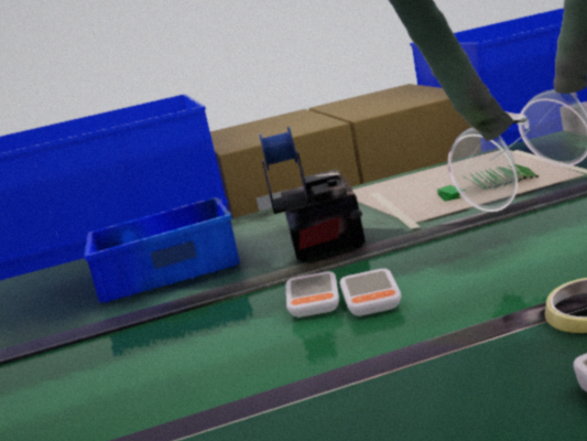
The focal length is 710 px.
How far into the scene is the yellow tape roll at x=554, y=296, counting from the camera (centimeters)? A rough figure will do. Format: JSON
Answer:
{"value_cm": 79}
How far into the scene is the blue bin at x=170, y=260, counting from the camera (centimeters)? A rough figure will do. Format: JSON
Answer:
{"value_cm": 114}
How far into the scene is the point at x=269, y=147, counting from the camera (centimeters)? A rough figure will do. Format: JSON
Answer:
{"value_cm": 111}
